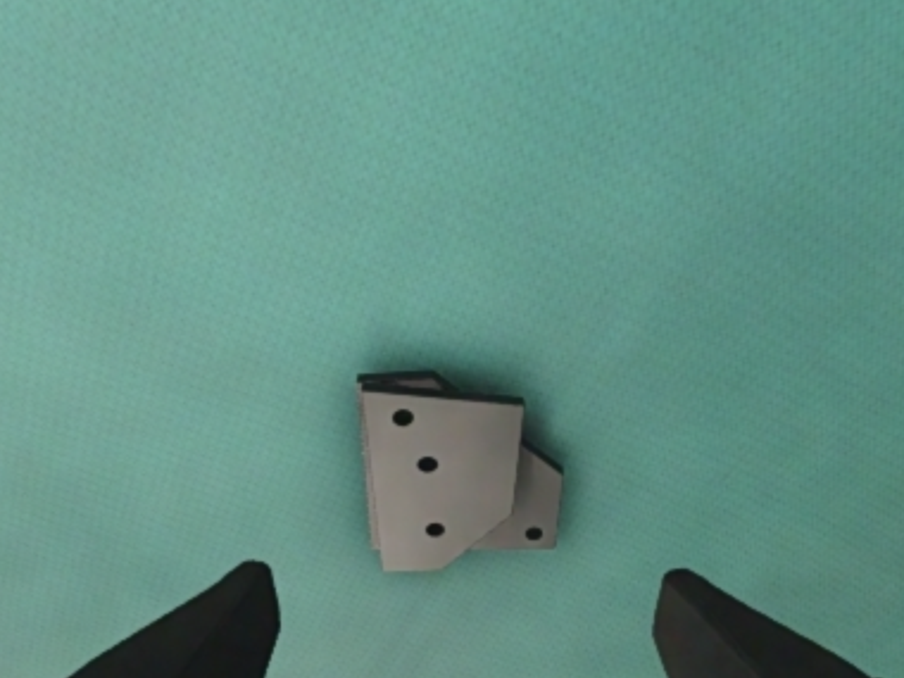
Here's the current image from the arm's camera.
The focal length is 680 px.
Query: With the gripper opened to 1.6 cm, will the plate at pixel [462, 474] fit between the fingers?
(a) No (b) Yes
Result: a
